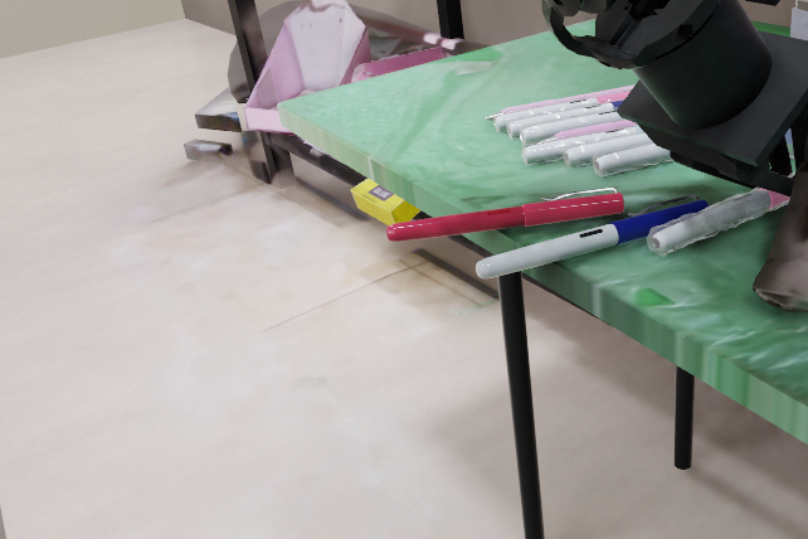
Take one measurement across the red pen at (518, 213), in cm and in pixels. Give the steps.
Physical span ≈ 13.8 cm
Endpoints: (386, 233), (624, 198)
Span in pixels = √((624 - 386)² + (233 - 198)²) = 241 px
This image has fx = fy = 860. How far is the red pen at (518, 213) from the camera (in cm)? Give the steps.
Distance from the camera = focal length × physical span / span in pixels = 860 × 13.8 / 241 = 49.2 cm
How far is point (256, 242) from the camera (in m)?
1.702
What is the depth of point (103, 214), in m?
1.892
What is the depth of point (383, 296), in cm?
147.1
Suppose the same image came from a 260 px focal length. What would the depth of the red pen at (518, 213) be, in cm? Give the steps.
Distance from the camera = focal length × physical span / span in pixels = 260 × 13.8 / 241 = 14.9 cm
